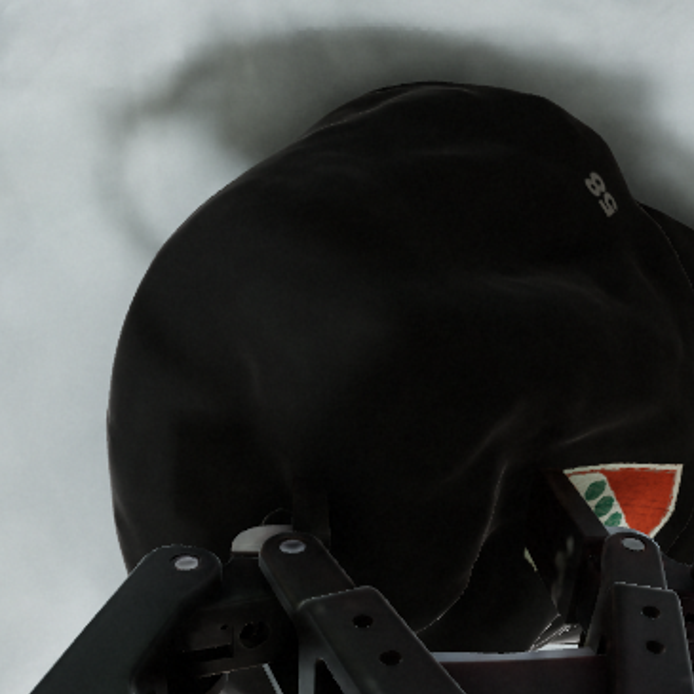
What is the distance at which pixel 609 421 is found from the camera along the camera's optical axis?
0.578 ft

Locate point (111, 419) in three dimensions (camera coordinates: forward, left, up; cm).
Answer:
(18.5, 6.5, -1.9)

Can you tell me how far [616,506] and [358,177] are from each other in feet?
0.41

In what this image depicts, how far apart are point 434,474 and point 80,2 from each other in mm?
179

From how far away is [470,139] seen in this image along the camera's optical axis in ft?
0.61

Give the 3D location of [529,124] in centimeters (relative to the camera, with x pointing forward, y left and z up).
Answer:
(19.0, -5.2, 6.5)

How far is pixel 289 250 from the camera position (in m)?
0.15

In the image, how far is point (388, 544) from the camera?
0.15 meters

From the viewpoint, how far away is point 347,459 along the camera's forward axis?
0.14m

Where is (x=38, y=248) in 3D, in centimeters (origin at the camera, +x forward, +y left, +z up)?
(21.1, 9.9, 3.5)

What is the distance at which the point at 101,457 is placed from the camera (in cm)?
23.0

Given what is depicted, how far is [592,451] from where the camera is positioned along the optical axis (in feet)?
0.61

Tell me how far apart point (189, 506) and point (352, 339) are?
0.218 feet

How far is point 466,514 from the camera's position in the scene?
0.504 ft

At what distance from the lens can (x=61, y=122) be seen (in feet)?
0.67
